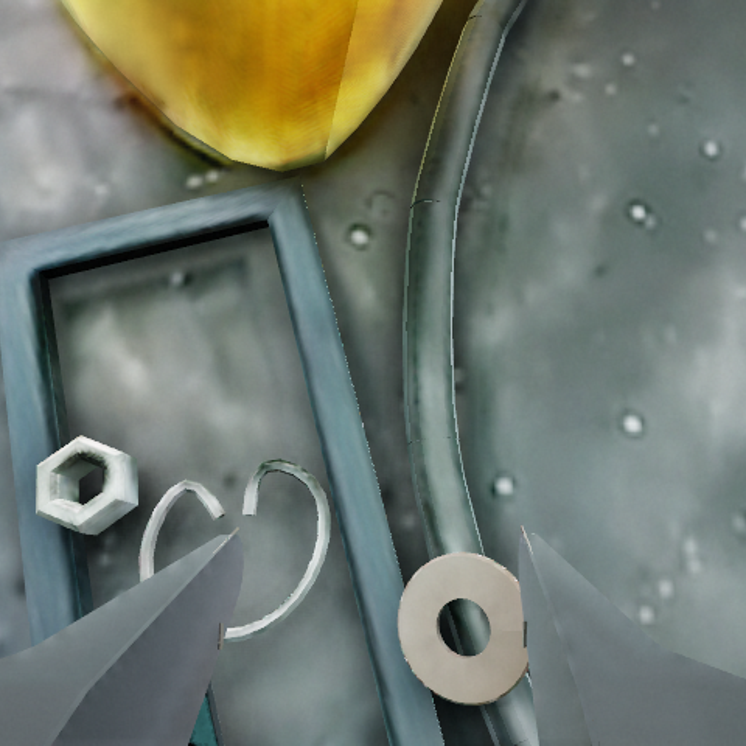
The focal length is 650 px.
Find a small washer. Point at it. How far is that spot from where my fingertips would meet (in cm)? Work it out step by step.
Where the fingertips would meet: at (376, 551), depth ≈ 7.9 cm
Small washer: at (418, 647), depth ≈ 10.9 cm
Forward = object depth − fingertip depth = 10.9 − 7.9 = 3.0 cm
Right of the fingertips ≈ 0.5 cm
Down from the fingertips ≈ 2.4 cm
Total distance = √(forward² + right² + down²) = √(3.0² + 0.5² + 2.4²) = 3.9 cm
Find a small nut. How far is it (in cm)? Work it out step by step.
Pixel: (117, 499)
Edges: (70, 528), (103, 444)
Size in the image = √((103 − 70)² + (528 − 444)²) = 90 px
Physical size ≈ 1.4 cm
Distance = focal length × physical size ÷ size in the image = 650 × 1.4 ÷ 90 = 10.1 cm
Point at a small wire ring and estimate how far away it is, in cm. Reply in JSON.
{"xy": [268, 620], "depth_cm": 11.0}
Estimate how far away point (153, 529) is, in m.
0.114
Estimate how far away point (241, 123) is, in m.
0.130
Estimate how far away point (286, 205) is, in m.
0.136
